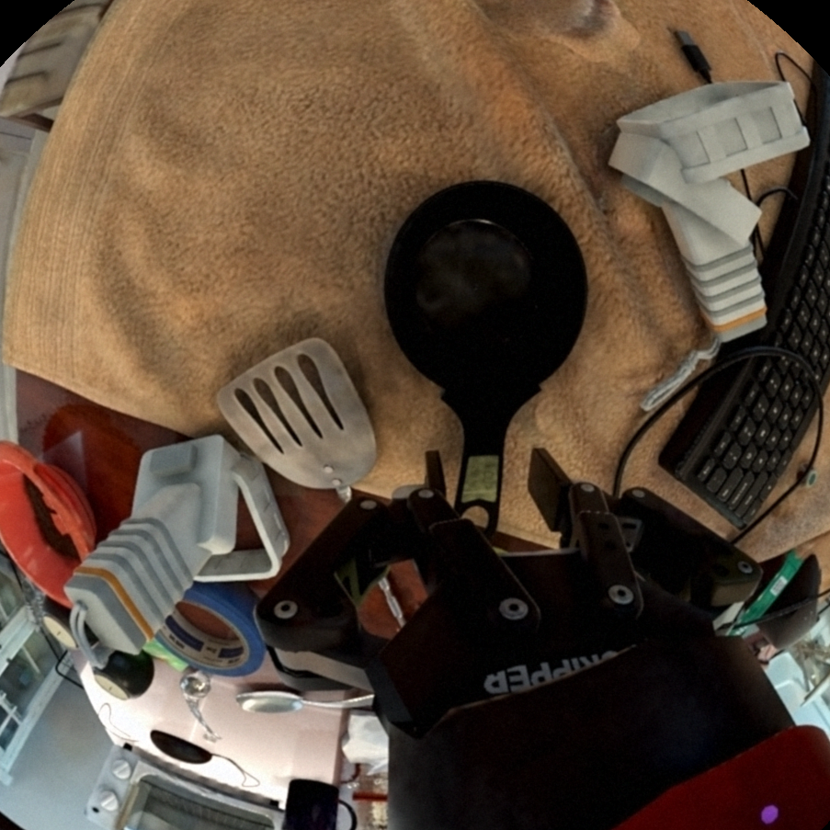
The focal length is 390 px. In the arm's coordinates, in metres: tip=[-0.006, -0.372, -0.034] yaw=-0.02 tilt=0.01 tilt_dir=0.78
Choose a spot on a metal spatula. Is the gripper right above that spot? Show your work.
Metal spatula: pixel (338, 464)
Where the gripper would land: (483, 462)
Gap right in the picture ≈ -0.071 m
Gap up in the picture ≈ -0.011 m
Picture right, in the arm's axes = (cos(yaw), sin(yaw)) = (cos(-0.02), sin(-0.02)) = (1.000, -0.020)
Picture up, in the arm's axes = (-sin(yaw), cos(yaw)) = (0.020, 1.000)
Move = gap right * picture right + gap up * picture up = -0.071 * (1.000, -0.020) + (-0.011) * (0.020, 1.000) = (-0.071, -0.010) m
Target = tip + move = (-0.006, -0.372) + (-0.071, -0.010) = (-0.077, -0.382) m
Length of the move = sqrt((-0.071)^2 + (-0.010)^2) = 0.072 m
Lined up (within 0.02 m)? 0.072 >= 0.02, so no
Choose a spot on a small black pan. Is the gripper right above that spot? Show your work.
Small black pan: pixel (504, 318)
Where the gripper would land: (483, 462)
Gap right in the picture ≈ 0.013 m
Gap up in the picture ≈ 0.063 m
Picture right, in the arm's axes = (cos(yaw), sin(yaw)) = (cos(-0.02), sin(-0.02)) = (1.000, -0.020)
Picture up, in the arm's axes = (-sin(yaw), cos(yaw)) = (0.020, 1.000)
Move = gap right * picture right + gap up * picture up = 0.013 * (1.000, -0.020) + 0.063 * (0.020, 1.000) = (0.014, 0.063) m
Target = tip + move = (-0.006, -0.372) + (0.014, 0.063) = (0.008, -0.309) m
Length of the move = sqrt(0.014^2 + 0.063^2) = 0.065 m
Lined up (within 0.02 m)? 0.065 >= 0.02, so no
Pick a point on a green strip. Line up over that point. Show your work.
Green strip: pixel (749, 616)
Where the gripper would land: (483, 462)
Gap right in the picture ≈ 0.316 m
Gap up in the picture ≈ -0.192 m
Picture right, in the arm's axes = (cos(yaw), sin(yaw)) = (cos(-0.02), sin(-0.02)) = (1.000, -0.020)
Picture up, in the arm's axes = (-sin(yaw), cos(yaw)) = (0.020, 1.000)
Move = gap right * picture right + gap up * picture up = 0.316 * (1.000, -0.020) + (-0.192) * (0.020, 1.000) = (0.312, -0.198) m
Target = tip + move = (-0.006, -0.372) + (0.312, -0.198) = (0.306, -0.570) m
Length of the move = sqrt(0.312^2 + (-0.198)^2) = 0.370 m
Lined up already (within 0.02 m)? 0.370 >= 0.02, so no
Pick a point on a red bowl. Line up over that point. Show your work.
Red bowl: pixel (23, 494)
Where the gripper would land: (483, 462)
Gap right in the picture ≈ -0.362 m
Gap up in the picture ≈ -0.040 m
Picture right, in the arm's axes = (cos(yaw), sin(yaw)) = (cos(-0.02), sin(-0.02)) = (1.000, -0.020)
Picture up, in the arm's axes = (-sin(yaw), cos(yaw)) = (0.020, 1.000)
Move = gap right * picture right + gap up * picture up = -0.362 * (1.000, -0.020) + (-0.040) * (0.020, 1.000) = (-0.363, -0.033) m
Target = tip + move = (-0.006, -0.372) + (-0.363, -0.033) = (-0.369, -0.405) m
Length of the move = sqrt((-0.363)^2 + (-0.033)^2) = 0.364 m
Lined up already (within 0.02 m)? 0.364 >= 0.02, so no
